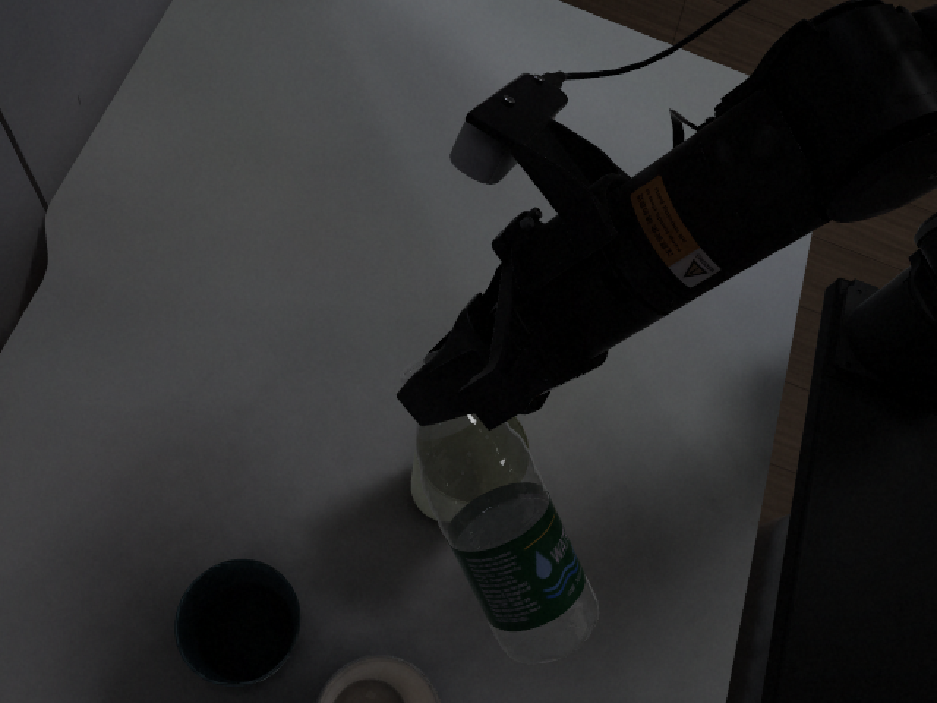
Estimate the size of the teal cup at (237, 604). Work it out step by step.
True span ≈ 7.2 cm
Edge pixels: (237, 559), (237, 686)
Apparent span = 686 - 559 = 127 px
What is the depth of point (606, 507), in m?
0.69
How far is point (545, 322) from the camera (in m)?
0.38
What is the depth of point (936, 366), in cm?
68.7
